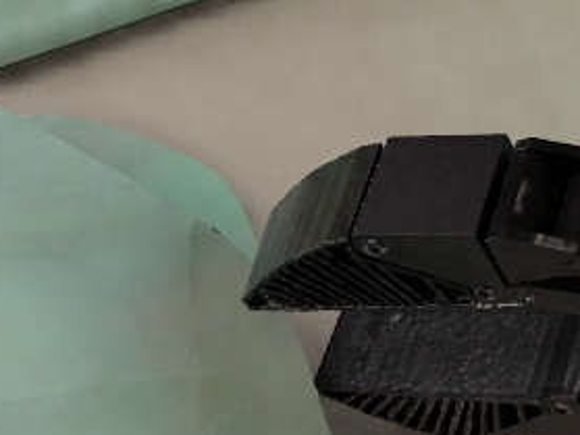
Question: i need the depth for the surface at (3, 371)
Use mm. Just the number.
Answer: 337

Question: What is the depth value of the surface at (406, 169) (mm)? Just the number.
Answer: 304

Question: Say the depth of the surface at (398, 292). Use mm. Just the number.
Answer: 311

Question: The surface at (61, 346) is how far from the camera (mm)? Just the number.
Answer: 344

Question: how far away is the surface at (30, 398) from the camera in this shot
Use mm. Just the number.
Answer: 331

